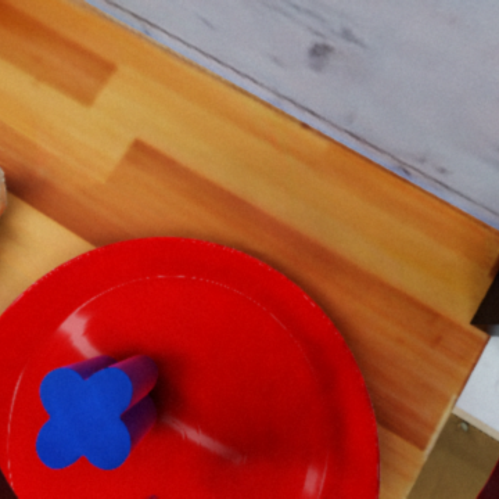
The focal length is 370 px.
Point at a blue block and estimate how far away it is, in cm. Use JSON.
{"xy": [106, 433], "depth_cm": 13.4}
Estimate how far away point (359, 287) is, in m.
0.181
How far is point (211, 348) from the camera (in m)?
0.176
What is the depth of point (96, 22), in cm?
20.6
